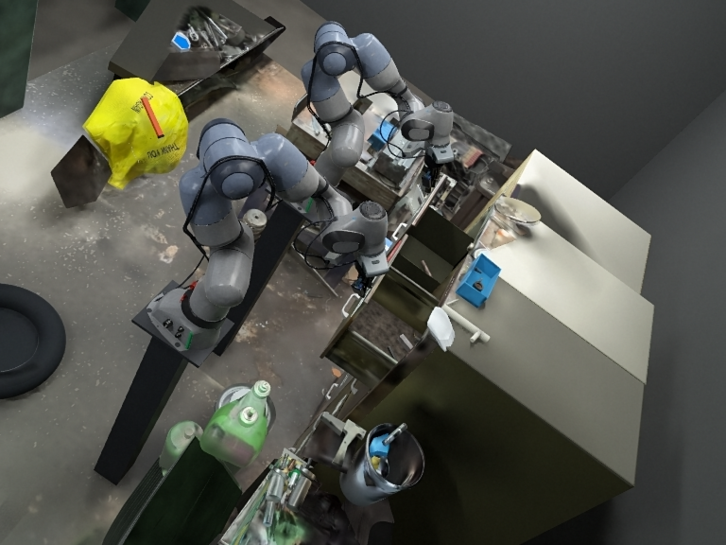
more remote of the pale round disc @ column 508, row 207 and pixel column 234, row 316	pixel column 234, row 316
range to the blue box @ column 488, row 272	2.12 meters
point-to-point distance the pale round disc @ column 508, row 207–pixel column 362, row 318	0.67 meters
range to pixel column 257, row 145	1.49 meters
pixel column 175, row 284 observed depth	2.00 meters
